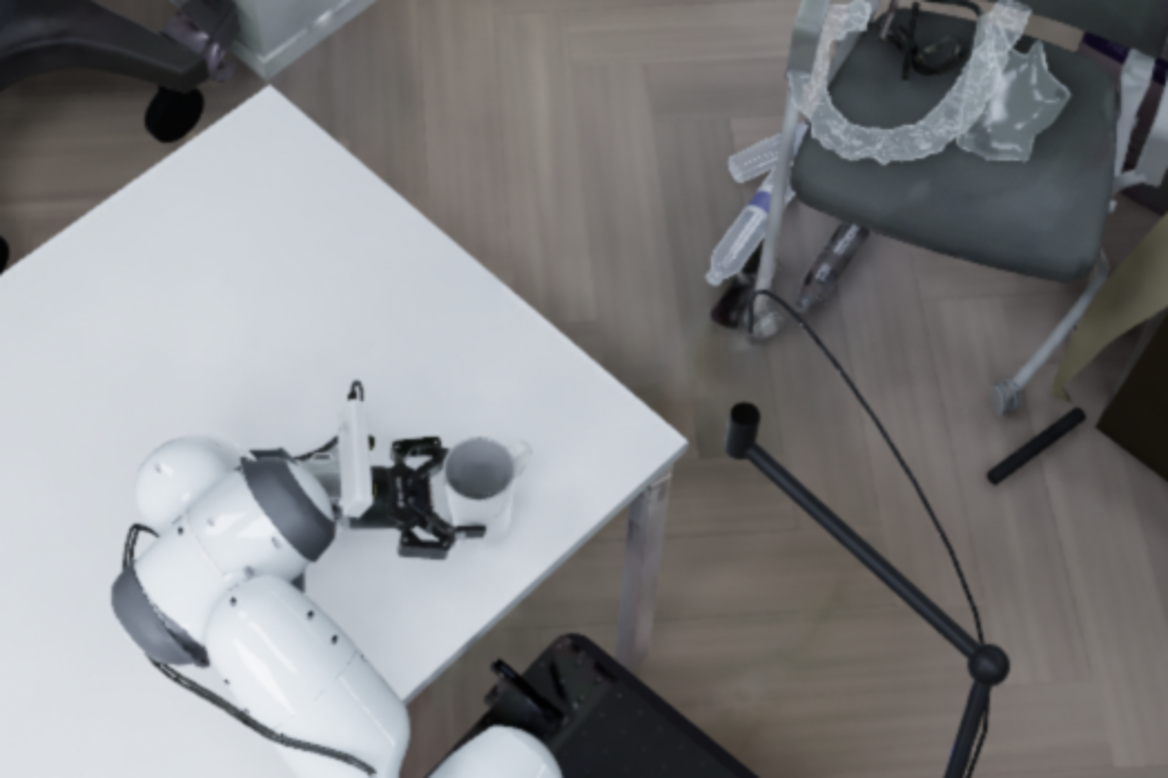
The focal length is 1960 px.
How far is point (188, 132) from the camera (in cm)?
361.4
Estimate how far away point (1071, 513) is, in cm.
320.0
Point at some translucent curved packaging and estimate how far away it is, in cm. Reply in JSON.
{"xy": [843, 18], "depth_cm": 315.2}
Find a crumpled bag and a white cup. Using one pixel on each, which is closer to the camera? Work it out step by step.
Crumpled bag: at (1028, 94), depth ≈ 297.9 cm
White cup: at (489, 493), depth ≈ 238.5 cm
Compare the depths: 238.5 < 297.9
Closer: white cup
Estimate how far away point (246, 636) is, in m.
1.667
